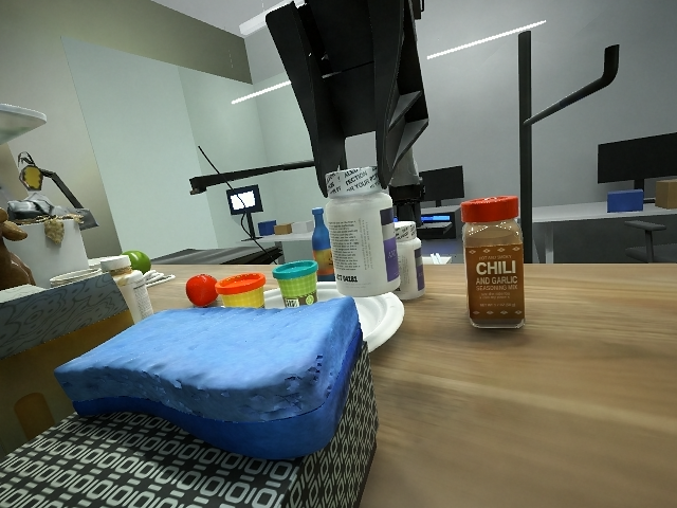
Question: distance from camera to the red strawberry toy near [201, 292], in cm?
Answer: 43.8cm

Question: I'm trying to figure out if the red lidded spice jar near [497, 249] or the blue kitchen sponge near [271, 377] is closer to the camera. Which?
Answer: the blue kitchen sponge

Question: How much further away from here is the point at [516, 259] than the white pill bottle near [372, 218], in cm?
Answer: 5.1cm

Question: How far is the point at [276, 465] from me, looking through this camera, in cm?
Answer: 9.3cm

